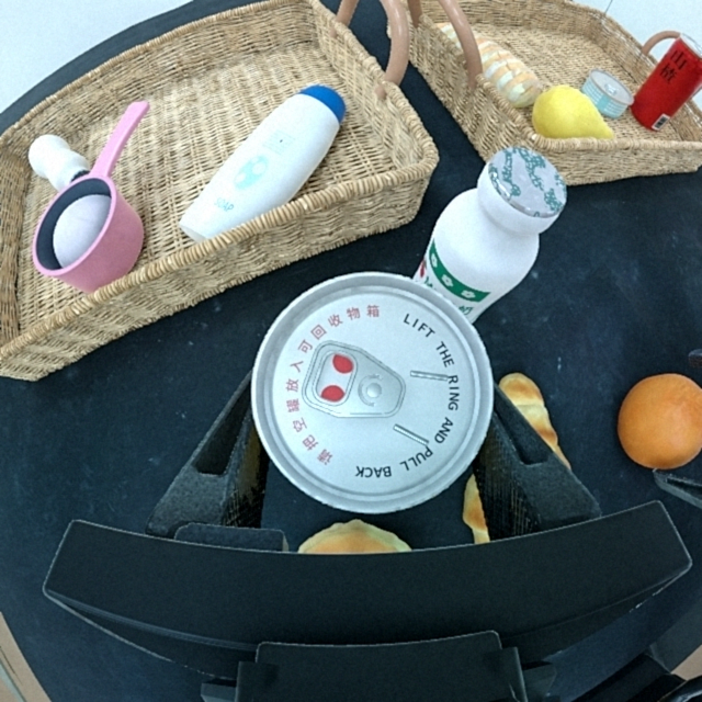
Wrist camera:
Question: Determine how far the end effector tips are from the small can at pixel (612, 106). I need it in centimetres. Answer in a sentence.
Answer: I'd put it at 43.1 centimetres.

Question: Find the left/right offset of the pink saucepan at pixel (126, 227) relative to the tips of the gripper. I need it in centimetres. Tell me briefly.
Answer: Estimate: 16.4 centimetres to the left.

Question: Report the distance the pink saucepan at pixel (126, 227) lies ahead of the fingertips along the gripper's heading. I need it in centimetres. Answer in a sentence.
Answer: It's 13.2 centimetres.

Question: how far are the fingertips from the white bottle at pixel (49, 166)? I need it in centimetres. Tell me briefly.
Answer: About 35.2 centimetres from the white bottle at pixel (49, 166).

